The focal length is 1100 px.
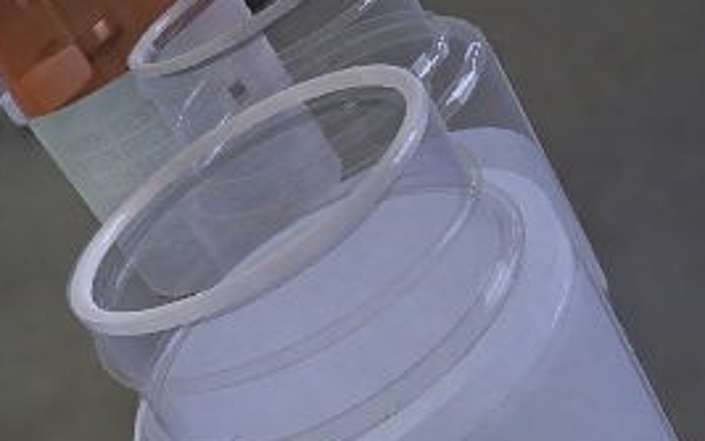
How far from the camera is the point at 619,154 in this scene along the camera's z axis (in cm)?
25.0

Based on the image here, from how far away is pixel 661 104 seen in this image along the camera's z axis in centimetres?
25.8

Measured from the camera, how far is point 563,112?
0.916 ft

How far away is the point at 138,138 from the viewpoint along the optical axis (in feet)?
0.758

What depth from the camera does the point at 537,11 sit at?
34.1 cm

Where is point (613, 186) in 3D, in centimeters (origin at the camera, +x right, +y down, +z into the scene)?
(5.4, -0.7, 24.0)

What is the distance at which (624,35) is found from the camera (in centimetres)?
29.7

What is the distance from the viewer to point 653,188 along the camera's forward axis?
9.12 inches

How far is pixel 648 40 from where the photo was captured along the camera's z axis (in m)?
0.288

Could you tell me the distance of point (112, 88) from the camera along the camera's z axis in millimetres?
226
